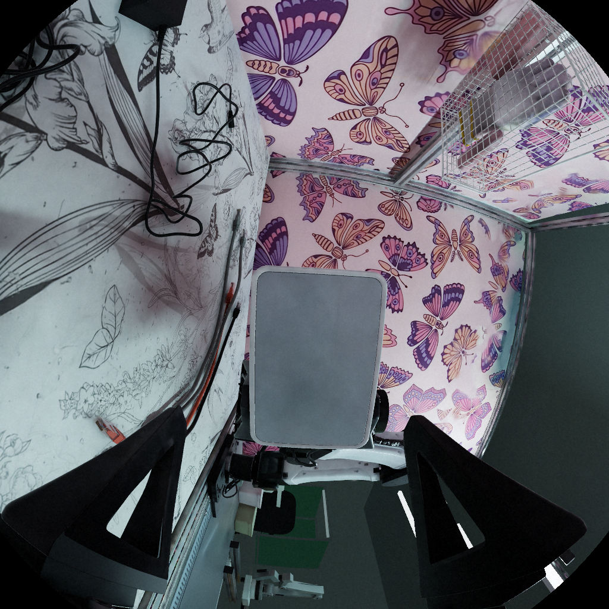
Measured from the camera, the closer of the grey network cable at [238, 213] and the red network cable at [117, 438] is the red network cable.
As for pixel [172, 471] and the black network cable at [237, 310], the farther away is the black network cable at [237, 310].
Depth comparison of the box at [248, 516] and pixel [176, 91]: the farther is the box at [248, 516].
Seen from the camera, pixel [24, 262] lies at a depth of 75 mm.
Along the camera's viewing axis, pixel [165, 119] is 166 mm out.
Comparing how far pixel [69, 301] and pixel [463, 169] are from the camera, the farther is pixel [463, 169].
